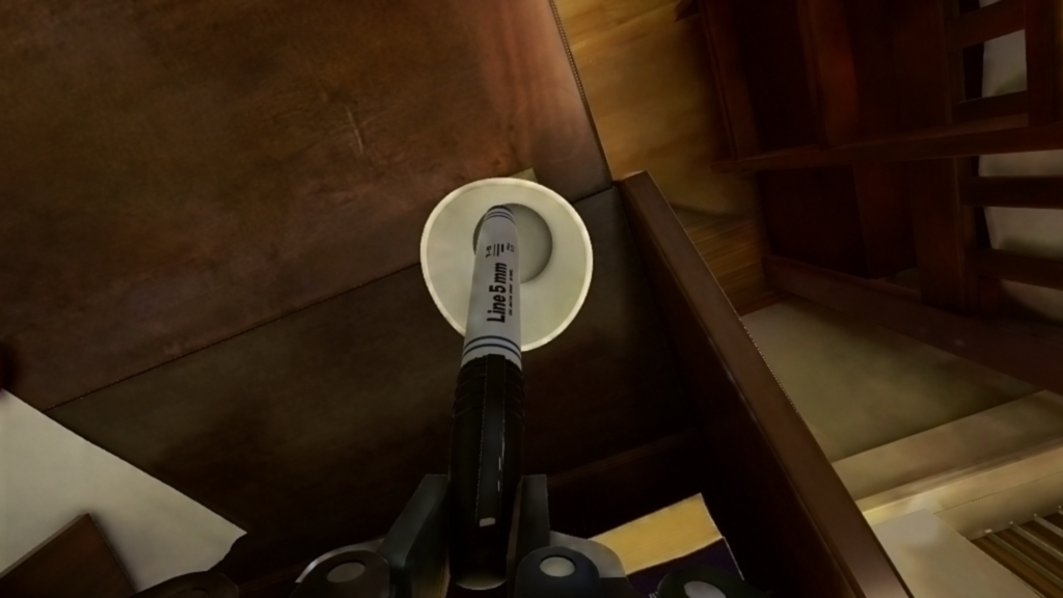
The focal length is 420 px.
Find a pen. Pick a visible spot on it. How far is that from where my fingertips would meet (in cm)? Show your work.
Where the fingertips would meet: at (486, 514), depth ≈ 10.4 cm
Pen: at (488, 311), depth ≈ 13.2 cm
Forward = object depth − fingertip depth = 13.2 − 10.4 = 2.8 cm
Right of the fingertips ≈ -0.2 cm
Down from the fingertips ≈ -4.9 cm
Total distance = √(forward² + right² + down²) = √(2.8² + (-0.2)² + (-4.9)²) = 5.6 cm
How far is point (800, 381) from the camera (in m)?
0.846
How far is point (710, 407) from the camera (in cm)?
29.9
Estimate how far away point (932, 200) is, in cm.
62.2
